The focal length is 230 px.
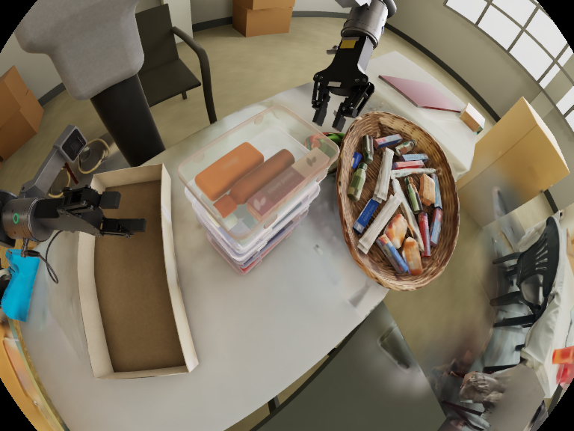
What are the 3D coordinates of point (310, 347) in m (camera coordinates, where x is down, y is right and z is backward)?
(0.249, 0.044, -0.378)

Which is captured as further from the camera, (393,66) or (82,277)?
(393,66)

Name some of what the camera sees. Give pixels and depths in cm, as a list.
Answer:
- packed clear tub (238, 173): 21.8 cm
- orange soap packet (409, 244): 44.9 cm
- dark armchair (170, 83): 100.9 cm
- flat rectangular panel (407, 90): 75.4 cm
- blue toothpaste carton (361, 221): 46.2 cm
- small oil bottle (414, 200): 50.3 cm

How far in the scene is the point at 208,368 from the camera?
33.4 centimetres

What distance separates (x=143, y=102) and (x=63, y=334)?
58.3cm

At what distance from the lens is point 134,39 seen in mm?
266

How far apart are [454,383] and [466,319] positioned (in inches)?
17.94

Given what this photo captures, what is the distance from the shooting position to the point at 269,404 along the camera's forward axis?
57.4 centimetres

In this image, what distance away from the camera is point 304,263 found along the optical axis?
44.4 centimetres

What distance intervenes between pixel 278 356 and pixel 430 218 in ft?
1.619

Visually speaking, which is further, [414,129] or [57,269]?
[414,129]

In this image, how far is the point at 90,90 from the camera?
27.6 cm

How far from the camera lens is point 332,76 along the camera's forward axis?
0.268m

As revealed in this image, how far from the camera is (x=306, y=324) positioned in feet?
1.297

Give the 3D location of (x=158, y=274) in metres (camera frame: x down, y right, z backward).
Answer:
(0.116, -0.251, -0.386)

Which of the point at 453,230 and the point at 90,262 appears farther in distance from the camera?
the point at 453,230

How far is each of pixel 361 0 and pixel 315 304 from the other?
20.19 inches

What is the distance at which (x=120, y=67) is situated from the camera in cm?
28.8
